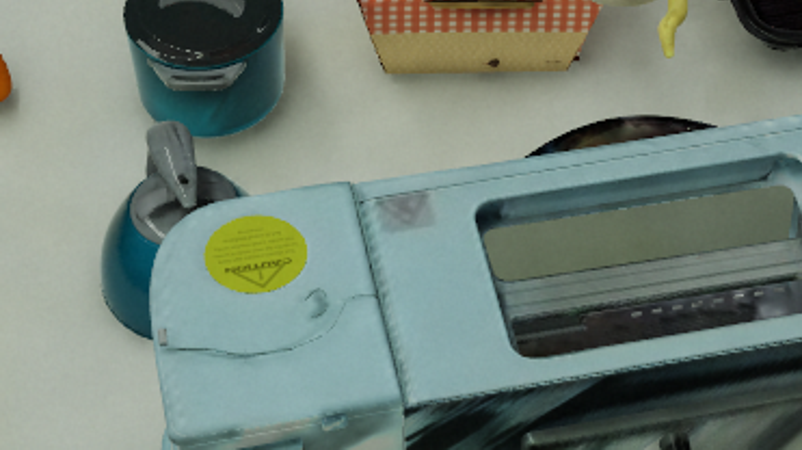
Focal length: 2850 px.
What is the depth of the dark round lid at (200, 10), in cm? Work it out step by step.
True span: about 11.2 cm
Edges: (123, 10), (280, 10)
Apparent span = 280 - 123 = 157 px
Depth = focal length * true span / apparent span = 2850 * 11.2 / 157 = 203.3 cm
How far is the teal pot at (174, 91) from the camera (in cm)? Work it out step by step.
True span: about 10.6 cm
Edges: (138, 89), (282, 61)
Apparent span = sqrt((282 - 138)^2 + (89 - 61)^2) = 147 px
Depth = focal length * true span / apparent span = 2850 * 10.6 / 147 = 205.5 cm
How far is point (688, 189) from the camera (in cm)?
180.6
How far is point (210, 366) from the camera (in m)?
1.67
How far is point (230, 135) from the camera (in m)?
2.07
